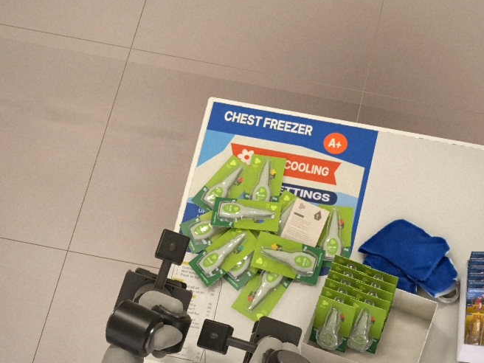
Lengthwise, the green glue packet at (289, 258) comes in at around 0.1 m.
